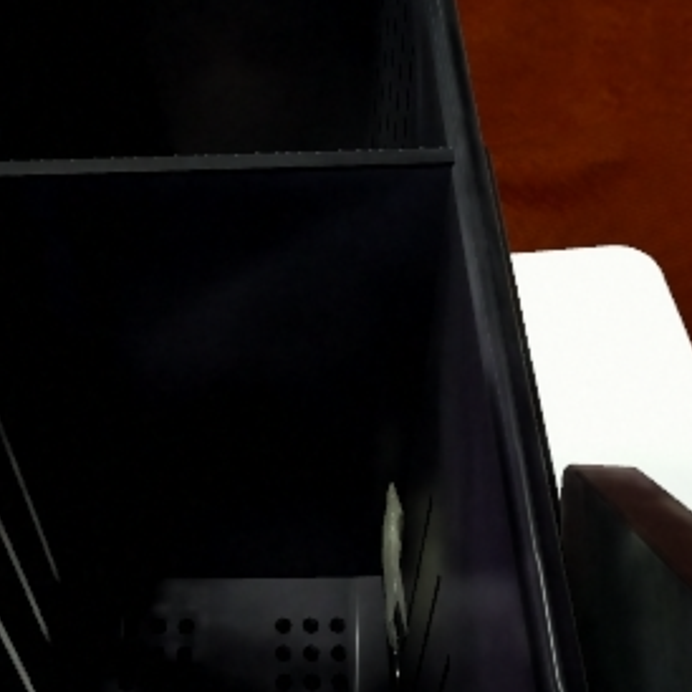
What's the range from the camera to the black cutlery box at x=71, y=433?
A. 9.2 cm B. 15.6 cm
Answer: B.
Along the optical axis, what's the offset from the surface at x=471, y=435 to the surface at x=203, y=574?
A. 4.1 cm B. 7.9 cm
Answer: B.
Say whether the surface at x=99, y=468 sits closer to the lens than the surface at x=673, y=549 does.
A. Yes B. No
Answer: B.
